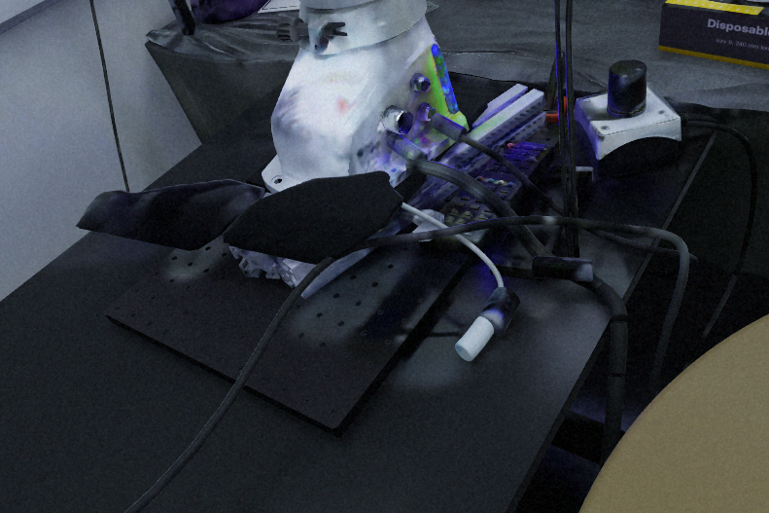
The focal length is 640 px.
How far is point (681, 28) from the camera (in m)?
0.757
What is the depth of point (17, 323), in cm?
66.3
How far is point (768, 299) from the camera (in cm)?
138.7
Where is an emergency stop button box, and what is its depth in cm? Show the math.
Location: (620, 139)
Opposite edges: (577, 140), (680, 118)
Span in pixels = sqrt((680 - 577)^2 + (140 - 118)^2) = 105 px
True span ≈ 10.7 cm
Distance from the camera = focal length * true span / span in pixels = 640 * 10.7 / 105 = 65.2 cm
